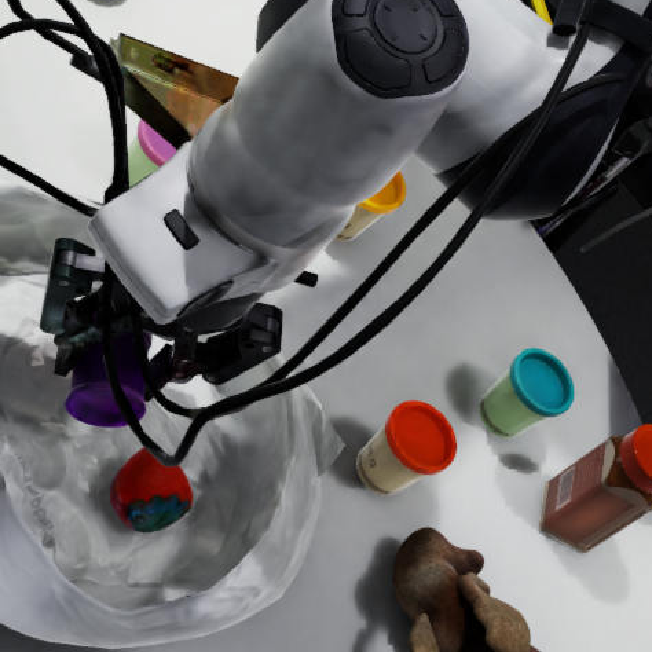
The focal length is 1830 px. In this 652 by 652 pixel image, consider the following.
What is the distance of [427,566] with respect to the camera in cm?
114.1

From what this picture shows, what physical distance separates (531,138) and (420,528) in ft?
1.278

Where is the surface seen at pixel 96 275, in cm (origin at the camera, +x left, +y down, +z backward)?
(12.4, -2.7, -99.4)

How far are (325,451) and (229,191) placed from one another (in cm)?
30.7

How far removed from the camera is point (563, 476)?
50.04 inches

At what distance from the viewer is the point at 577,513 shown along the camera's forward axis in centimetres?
124.4

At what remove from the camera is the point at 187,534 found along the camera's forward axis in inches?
43.94

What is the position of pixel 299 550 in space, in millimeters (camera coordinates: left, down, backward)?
(16, 135, -1102)

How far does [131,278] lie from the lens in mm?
885

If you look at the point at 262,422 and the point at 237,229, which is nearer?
the point at 237,229

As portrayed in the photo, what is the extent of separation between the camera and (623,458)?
1207mm

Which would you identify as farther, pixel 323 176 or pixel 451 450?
pixel 451 450

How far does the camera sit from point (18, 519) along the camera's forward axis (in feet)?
3.193

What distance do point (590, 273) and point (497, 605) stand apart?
146.7 centimetres

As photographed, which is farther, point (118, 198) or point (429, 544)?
point (429, 544)

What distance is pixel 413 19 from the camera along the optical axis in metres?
0.824

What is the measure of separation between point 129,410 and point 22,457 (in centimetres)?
15.9

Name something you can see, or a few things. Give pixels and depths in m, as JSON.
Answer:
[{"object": "brown plush animal", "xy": [469, 640], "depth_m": 1.130}, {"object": "red cap spice bottle", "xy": [585, 487], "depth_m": 1.234}, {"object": "red strawberry", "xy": [145, 483], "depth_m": 1.074}]
